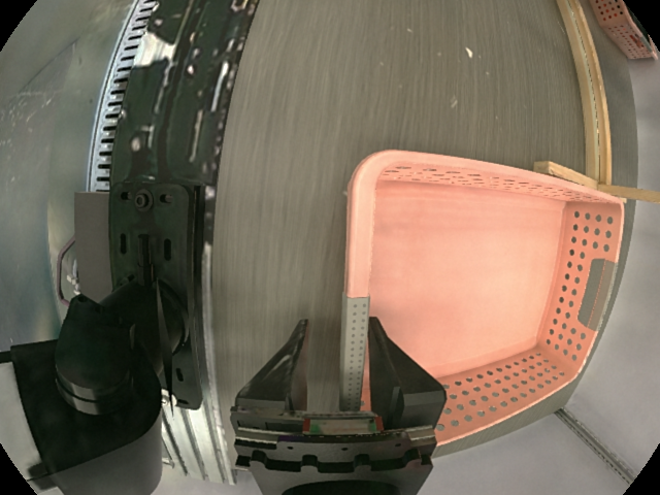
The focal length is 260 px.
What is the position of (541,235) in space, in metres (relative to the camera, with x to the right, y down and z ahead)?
(0.236, -0.013, 0.228)

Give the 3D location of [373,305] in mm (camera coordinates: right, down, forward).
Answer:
(36, 48, 214)

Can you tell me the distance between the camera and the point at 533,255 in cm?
23.1

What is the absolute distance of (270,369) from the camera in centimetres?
11.5

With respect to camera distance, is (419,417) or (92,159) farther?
(92,159)

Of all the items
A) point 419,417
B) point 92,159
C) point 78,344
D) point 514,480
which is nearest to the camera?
point 78,344

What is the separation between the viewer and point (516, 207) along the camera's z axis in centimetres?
21.5

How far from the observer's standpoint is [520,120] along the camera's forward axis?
0.198 m

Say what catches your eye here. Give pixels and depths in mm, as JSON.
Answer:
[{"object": "empty pink basket", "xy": [502, 237], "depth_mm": 219}, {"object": "wooden clothes rack", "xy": [595, 142], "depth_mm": 199}]

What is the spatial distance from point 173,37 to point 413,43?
20.0cm

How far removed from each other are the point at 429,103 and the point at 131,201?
240 mm

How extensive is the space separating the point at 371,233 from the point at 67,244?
247mm

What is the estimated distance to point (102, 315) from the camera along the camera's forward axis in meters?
0.093

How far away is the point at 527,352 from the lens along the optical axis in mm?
252

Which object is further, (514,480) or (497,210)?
(514,480)

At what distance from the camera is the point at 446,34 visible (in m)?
0.170

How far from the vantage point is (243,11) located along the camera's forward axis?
0.473ft

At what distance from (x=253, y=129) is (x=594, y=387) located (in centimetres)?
79.8
